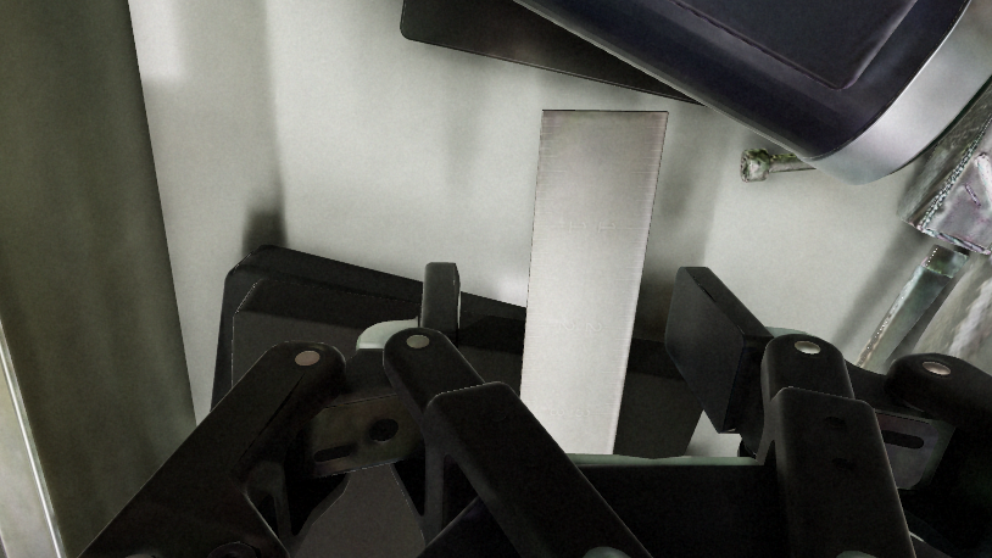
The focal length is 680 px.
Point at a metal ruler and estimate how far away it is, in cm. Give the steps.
Location: (577, 305)
Edge pixels: (528, 275), (640, 283)
Size in pixels = sqrt((640 - 528)^2 + (283 - 275)^2) = 112 px
True size ≈ 2.6 cm
Distance from the camera = focal length * true size / size in pixels = 680 * 2.6 / 112 = 15.8 cm
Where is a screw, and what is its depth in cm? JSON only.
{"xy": [751, 171], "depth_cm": 17.3}
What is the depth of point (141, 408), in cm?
20.6
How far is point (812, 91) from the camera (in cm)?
12.6
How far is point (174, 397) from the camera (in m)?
0.226
